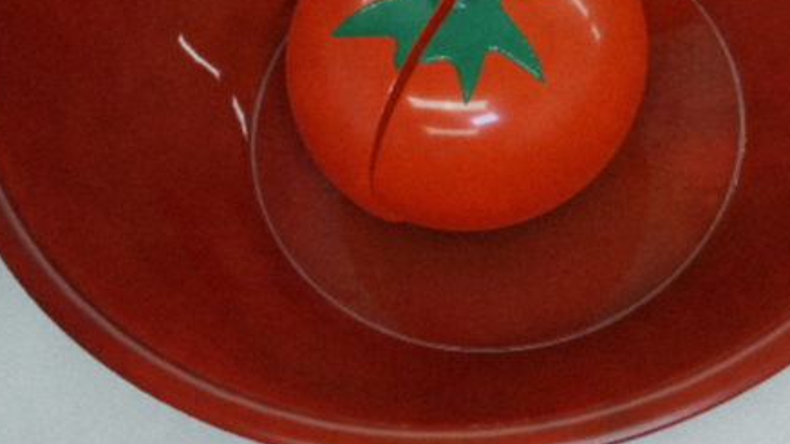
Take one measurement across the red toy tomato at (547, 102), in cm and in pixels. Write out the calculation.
Physical span ≈ 3.6 cm
Edges: (433, 33), (619, 146)
Span in the image = √((619 - 433)² + (146 - 33)²) = 218 px
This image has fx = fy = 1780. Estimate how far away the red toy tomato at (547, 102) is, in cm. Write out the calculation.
Depth = focal length × physical span / span in the image = 1780 × 3.6 / 218 = 29.4 cm
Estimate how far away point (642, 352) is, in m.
0.285
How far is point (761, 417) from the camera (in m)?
0.292
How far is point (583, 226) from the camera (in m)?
0.306
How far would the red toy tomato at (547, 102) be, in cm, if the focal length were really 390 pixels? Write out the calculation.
Depth = focal length × physical span / span in the image = 390 × 3.6 / 218 = 6.4 cm
